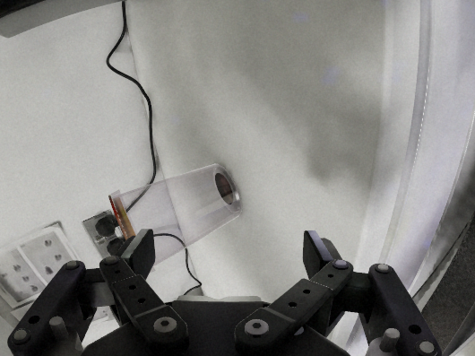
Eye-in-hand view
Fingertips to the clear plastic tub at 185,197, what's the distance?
~13.3 cm
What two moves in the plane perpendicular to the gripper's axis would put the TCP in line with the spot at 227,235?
1.8 cm left, 11.1 cm down
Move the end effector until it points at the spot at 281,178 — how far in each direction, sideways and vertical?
4.0 cm right, 2.0 cm up
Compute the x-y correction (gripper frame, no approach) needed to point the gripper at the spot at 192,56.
4.9 cm left, 13.8 cm up
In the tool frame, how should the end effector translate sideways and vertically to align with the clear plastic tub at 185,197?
5.4 cm left, 1.4 cm down
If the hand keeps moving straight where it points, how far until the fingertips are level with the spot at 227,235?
~23.7 cm
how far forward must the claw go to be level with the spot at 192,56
~15.9 cm
